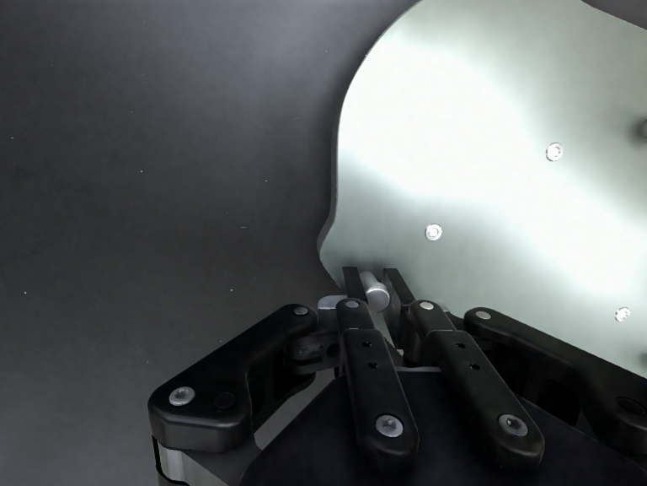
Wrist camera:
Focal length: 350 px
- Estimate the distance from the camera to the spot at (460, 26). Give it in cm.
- That's 14.9 centimeters.
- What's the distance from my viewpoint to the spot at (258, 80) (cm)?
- It's about 17.7 centimeters away.
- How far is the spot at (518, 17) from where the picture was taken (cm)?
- 15.0 centimeters, roughly.
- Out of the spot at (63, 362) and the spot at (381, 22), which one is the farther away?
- The spot at (63, 362) is further away.
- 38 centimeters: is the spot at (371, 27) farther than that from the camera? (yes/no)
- no
